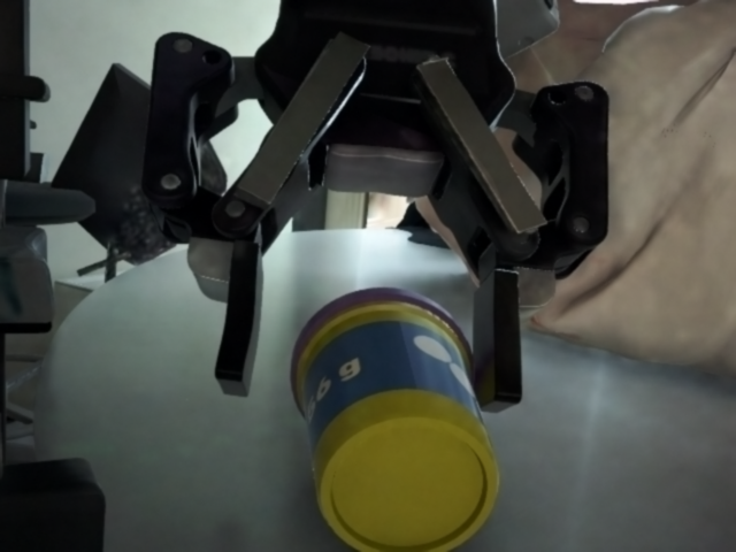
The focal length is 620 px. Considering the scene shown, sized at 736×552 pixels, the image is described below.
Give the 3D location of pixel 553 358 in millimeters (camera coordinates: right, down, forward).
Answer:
(88, 39, 294)

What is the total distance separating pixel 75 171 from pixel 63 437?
4.046 feet

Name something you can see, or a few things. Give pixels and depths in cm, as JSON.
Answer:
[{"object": "blue yellow container", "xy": [374, 452], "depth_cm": 12.3}]

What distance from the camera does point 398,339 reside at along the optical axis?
0.475ft

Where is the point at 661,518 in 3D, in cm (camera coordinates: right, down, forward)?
(7.6, 6.3, 16.1)

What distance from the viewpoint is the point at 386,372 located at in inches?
5.21

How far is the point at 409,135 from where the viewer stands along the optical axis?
0.18 meters

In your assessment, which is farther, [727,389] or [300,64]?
[727,389]

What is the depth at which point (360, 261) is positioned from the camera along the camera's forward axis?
1.702ft

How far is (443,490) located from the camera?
12.8 centimetres

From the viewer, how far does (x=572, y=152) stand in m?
0.18

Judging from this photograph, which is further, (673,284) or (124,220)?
(124,220)

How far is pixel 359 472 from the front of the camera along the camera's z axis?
0.12 meters

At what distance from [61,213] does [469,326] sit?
1077 mm

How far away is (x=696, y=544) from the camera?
5.92 inches

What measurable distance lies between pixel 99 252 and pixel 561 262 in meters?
1.87

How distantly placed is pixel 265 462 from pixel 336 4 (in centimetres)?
14.1
